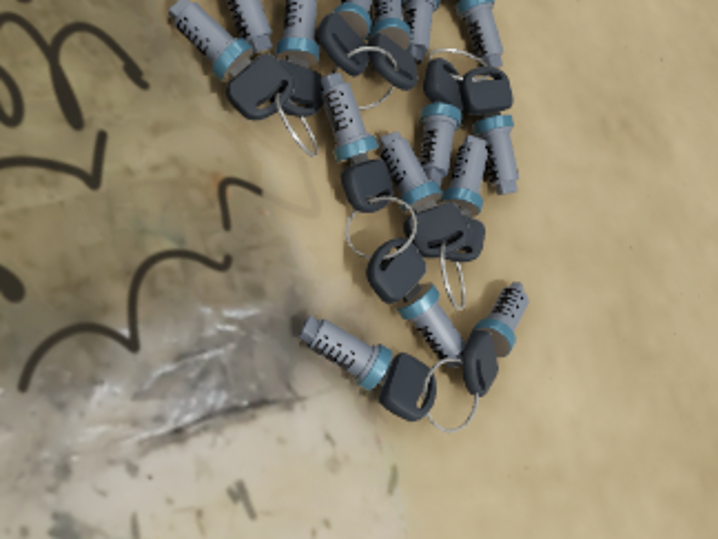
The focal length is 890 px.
(1) Camera-to-spot at pixel <552, 475> range in millimetres? Answer in a sentence.
Solution: The picture puts the spot at pixel <552, 475> at a depth of 365 millimeters.
(2) How far apart are the spot at pixel <685, 526> and the spot at pixel <386, 329> in real space, point to point in millimetres? Answer in a sentence.
Solution: The direct distance between the spot at pixel <685, 526> and the spot at pixel <386, 329> works out to 165 millimeters.
(3) I need the actual distance from the spot at pixel <357, 529> to the spot at pixel <634, 438>, not the on-screen one. (in millimetres) Answer in a sentence.
Solution: Between the spot at pixel <357, 529> and the spot at pixel <634, 438>, the distance is 146 millimeters.
(4) What's the camera depth reading for the spot at pixel <386, 329> in millimetres? Answer in a sentence.
Solution: The range from the camera to the spot at pixel <386, 329> is 346 millimeters.
(5) How far does the camera sit from the spot at pixel <685, 526> in millimetres? Answer in a sentence.
Solution: The spot at pixel <685, 526> lies at roughly 393 millimeters from the camera.
